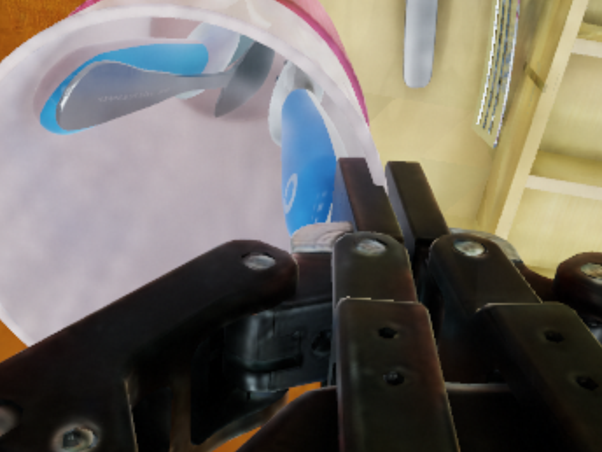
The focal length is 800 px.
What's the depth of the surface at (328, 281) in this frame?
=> 13 cm
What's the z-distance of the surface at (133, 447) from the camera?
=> 8 cm
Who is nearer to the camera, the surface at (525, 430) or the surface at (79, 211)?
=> The surface at (525, 430)
